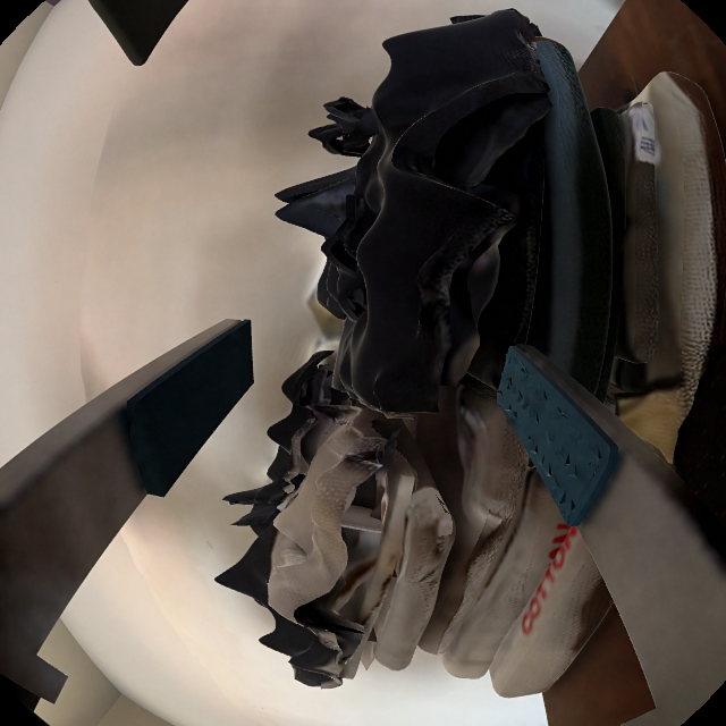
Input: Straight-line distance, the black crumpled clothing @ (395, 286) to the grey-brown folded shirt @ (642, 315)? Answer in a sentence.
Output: The distance of the black crumpled clothing @ (395, 286) from the grey-brown folded shirt @ (642, 315) is about 13.1 centimeters.
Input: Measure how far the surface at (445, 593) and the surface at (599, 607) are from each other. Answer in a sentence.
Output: A straight line from the surface at (445, 593) to the surface at (599, 607) would be 11.1 centimeters long.
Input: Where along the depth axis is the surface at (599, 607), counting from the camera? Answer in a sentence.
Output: The surface at (599, 607) lies at roughly 13.3 centimeters from the camera.
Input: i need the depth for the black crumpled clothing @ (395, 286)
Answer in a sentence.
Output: From the viewpoint of this photo, the black crumpled clothing @ (395, 286) is 15.7 centimeters away.
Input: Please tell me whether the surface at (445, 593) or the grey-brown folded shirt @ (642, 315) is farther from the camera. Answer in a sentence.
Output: Of the pair the surface at (445, 593) and the grey-brown folded shirt @ (642, 315), the one farther out is the surface at (445, 593).
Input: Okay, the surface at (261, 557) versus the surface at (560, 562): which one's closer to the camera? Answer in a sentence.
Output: Of the surface at (261, 557) and the surface at (560, 562), the camera is closer to the surface at (560, 562).
